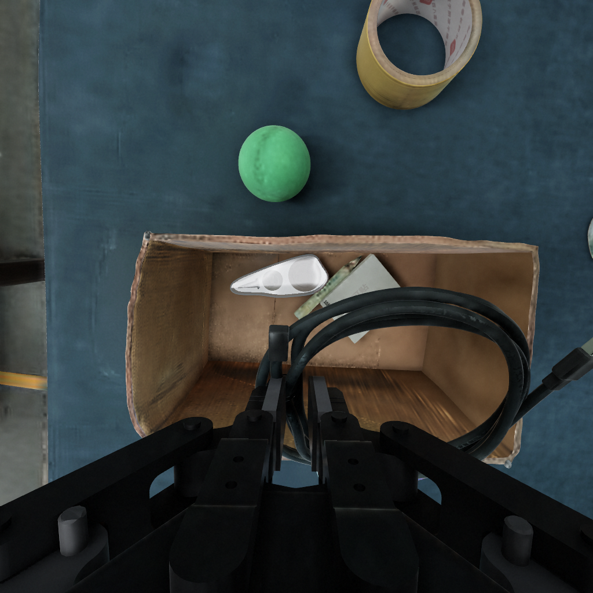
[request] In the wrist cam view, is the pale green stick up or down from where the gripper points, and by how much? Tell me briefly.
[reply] 2.2 centimeters up in the wrist view.
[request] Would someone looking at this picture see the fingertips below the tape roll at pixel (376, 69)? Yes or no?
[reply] Yes.
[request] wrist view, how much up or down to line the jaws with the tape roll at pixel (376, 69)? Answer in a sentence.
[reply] Moving 21.0 centimeters up aligns it.
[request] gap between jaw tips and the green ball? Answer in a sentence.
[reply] The fingertips are 20.8 centimeters from the green ball.
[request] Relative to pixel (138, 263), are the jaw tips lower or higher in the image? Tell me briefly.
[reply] The jaw tips are lower in the image.
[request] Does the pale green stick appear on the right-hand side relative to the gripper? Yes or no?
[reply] Yes
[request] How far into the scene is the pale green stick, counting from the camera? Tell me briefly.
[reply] Roughly 34.8 centimeters.
